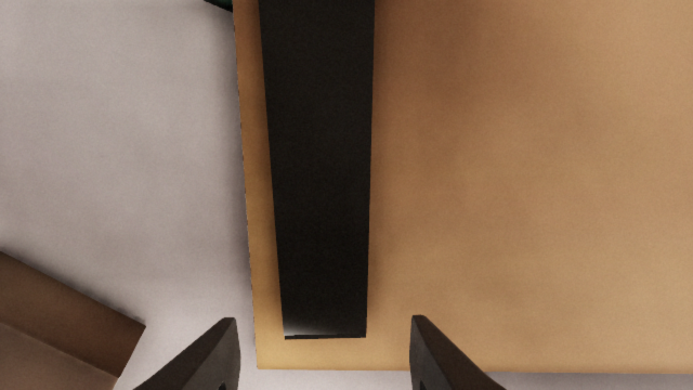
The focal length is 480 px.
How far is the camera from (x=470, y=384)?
0.077 m

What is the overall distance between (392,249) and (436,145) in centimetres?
3.1

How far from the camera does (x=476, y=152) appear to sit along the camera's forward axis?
0.119m

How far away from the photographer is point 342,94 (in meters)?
0.108

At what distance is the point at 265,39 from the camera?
102mm

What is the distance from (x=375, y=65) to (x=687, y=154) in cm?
8.3

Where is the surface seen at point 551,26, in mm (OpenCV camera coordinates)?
(45, -37, 107)

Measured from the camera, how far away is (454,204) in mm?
125

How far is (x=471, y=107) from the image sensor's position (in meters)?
0.114

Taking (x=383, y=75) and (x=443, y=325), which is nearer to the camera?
(x=383, y=75)

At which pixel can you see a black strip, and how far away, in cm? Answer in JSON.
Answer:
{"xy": [308, 124], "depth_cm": 11.1}

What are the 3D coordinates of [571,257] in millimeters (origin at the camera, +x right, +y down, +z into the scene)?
(63, 17, 134)

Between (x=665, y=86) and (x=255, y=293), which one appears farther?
(x=255, y=293)

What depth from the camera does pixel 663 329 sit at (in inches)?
5.81

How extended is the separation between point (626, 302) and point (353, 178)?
0.092m

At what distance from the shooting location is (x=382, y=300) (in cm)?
13.9
